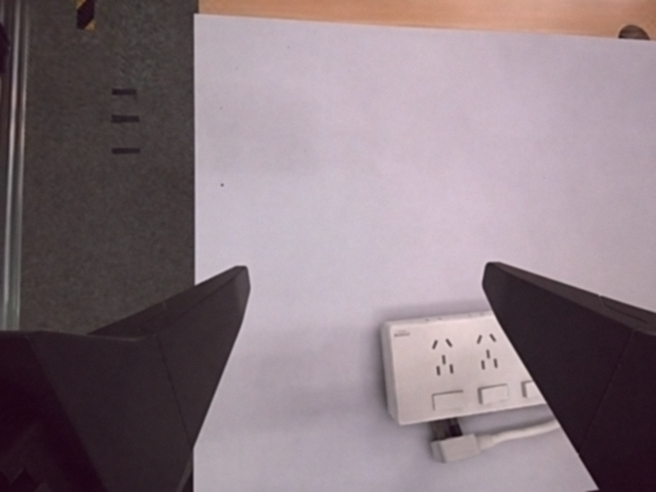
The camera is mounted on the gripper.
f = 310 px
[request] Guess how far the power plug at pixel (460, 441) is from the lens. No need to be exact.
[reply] 27 centimeters
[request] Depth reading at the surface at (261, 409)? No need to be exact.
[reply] 28 centimeters
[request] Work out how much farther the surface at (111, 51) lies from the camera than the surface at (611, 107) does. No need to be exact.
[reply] 54 centimeters
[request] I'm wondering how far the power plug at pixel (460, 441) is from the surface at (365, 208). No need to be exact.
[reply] 22 centimeters
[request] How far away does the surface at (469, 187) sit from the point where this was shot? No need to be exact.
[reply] 33 centimeters
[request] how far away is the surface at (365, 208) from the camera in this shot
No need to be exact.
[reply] 31 centimeters
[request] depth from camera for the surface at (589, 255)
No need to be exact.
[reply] 34 centimeters
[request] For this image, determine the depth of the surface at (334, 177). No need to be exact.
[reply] 31 centimeters
